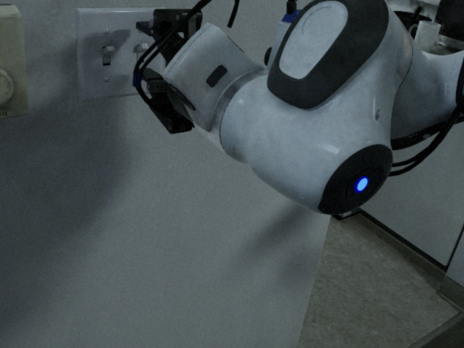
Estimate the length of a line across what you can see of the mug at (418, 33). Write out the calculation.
Actual size ≈ 12.0 cm
Edges: (408, 30), (435, 39)
Apparent size = sqrt((435 - 408)^2 + (39 - 30)^2) = 28 px
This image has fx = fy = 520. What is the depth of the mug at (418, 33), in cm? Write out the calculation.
Depth = focal length * actual size / apparent size = 520 * 12.0 / 28 = 222.9 cm
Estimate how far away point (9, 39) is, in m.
0.52
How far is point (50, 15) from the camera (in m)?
0.58
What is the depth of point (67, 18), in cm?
59.1
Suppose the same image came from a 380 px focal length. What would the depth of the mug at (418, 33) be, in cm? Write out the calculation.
Depth = focal length * actual size / apparent size = 380 * 12.0 / 28 = 162.9 cm
